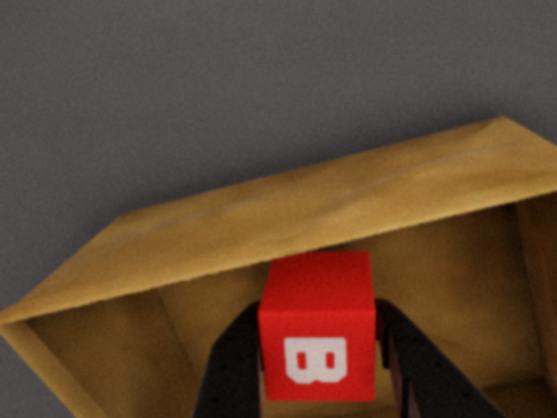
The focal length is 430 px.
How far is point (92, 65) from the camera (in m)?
0.13
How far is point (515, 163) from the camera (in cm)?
9.1
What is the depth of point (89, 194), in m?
0.14
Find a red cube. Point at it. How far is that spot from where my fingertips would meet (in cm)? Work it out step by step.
Where the fingertips would meet: at (325, 306), depth ~ 13.4 cm
Red cube: at (328, 328), depth ~ 10.8 cm
Forward = object depth - fingertip depth = 10.8 - 13.4 = -2.6 cm
Right of the fingertips ~ 0.1 cm
Down from the fingertips ~ -0.3 cm
Total distance = sqrt(forward**2 + right**2 + down**2) = sqrt((-2.6)**2 + 0.1**2 + (-0.3)**2) = 2.6 cm
